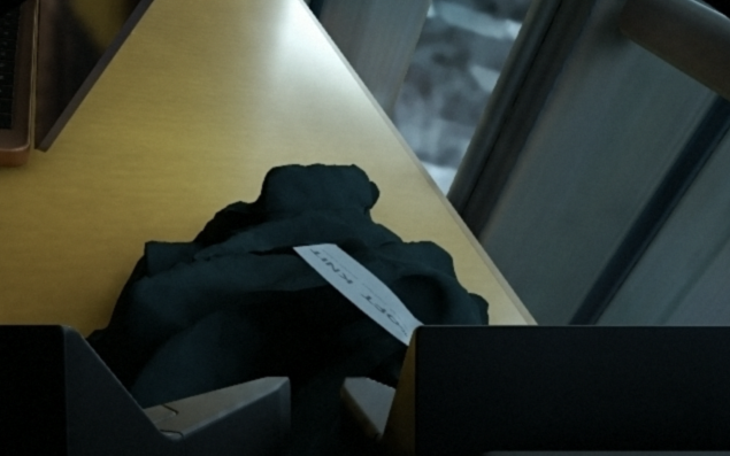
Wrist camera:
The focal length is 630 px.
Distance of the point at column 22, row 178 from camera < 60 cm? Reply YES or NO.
YES
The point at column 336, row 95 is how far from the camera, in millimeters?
Estimated at 572 mm.
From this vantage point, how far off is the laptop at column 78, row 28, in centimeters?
39.0 cm or so.
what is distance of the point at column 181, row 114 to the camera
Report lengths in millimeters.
Around 458 mm.
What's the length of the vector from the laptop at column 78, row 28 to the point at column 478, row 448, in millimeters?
It's about 417 mm.
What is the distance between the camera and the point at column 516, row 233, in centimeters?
About 52.1 cm.
